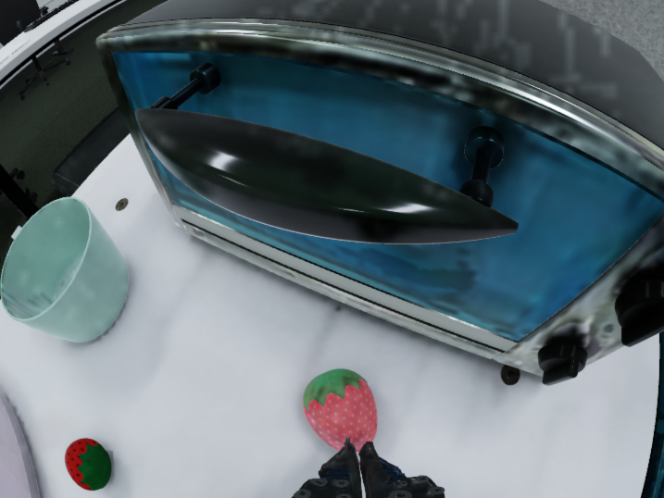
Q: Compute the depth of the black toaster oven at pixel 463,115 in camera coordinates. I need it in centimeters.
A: The depth is 9.6 centimeters.
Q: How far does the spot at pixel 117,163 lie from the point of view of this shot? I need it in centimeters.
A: 37.0 centimeters from the camera.
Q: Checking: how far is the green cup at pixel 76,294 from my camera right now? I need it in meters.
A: Depth: 0.195 meters.
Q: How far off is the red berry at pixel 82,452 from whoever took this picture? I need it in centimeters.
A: Somewhere near 16.3 centimeters.
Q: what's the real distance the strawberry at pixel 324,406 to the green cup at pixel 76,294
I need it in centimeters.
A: About 20.3 centimeters apart.
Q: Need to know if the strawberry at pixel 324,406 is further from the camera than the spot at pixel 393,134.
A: yes
